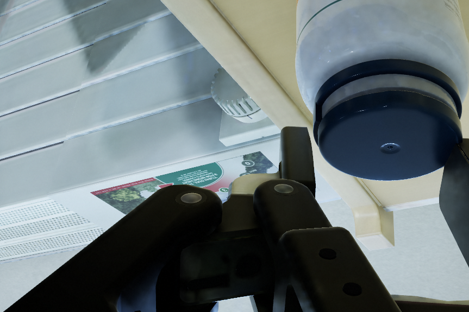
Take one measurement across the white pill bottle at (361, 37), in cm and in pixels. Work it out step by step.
Actual size ≈ 4.7 cm
Opposite edges: (296, 37), (466, 37)
Size in the image = 466 - 296 = 170 px
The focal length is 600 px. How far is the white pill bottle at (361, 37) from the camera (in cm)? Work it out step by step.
Depth = focal length × actual size / size in the image = 600 × 4.7 / 170 = 16.6 cm
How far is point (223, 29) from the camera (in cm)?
28.0
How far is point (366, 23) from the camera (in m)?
0.158
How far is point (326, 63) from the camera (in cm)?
16.3
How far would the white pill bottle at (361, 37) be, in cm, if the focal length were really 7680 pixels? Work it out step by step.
Depth = focal length × actual size / size in the image = 7680 × 4.7 / 170 = 212.3 cm
